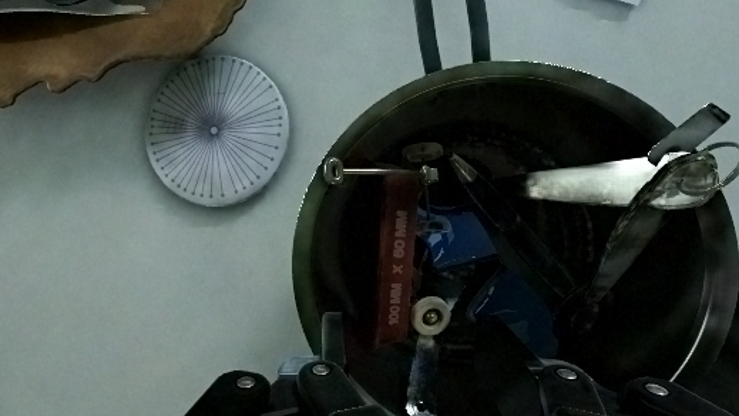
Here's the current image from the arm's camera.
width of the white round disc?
Measured across, the white round disc comes to 10.3 centimetres.
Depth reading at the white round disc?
From where the picture was taken, the white round disc is about 30.8 centimetres away.
